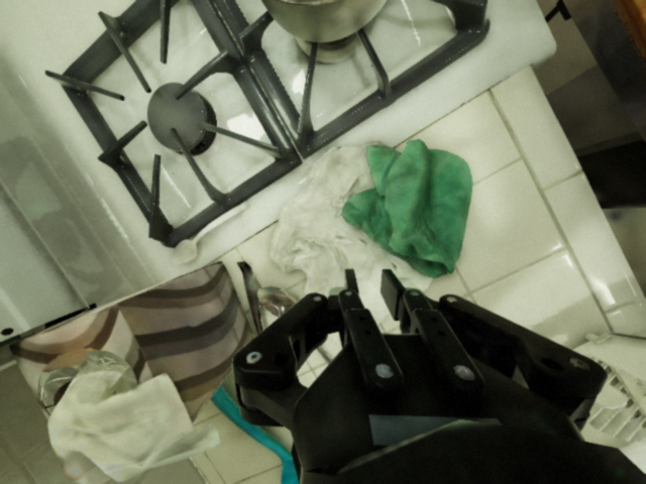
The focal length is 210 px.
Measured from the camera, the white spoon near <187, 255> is 29.5 cm away.
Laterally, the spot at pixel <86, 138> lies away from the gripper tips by 36.9 cm to the left.
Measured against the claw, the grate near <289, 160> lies left.
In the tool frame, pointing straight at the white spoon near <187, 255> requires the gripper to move down.
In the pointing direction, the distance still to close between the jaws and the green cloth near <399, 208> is 4.4 cm.
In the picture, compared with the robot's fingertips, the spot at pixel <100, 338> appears lower.
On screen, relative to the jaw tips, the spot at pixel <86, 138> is higher.
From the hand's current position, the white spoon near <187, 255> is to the left.
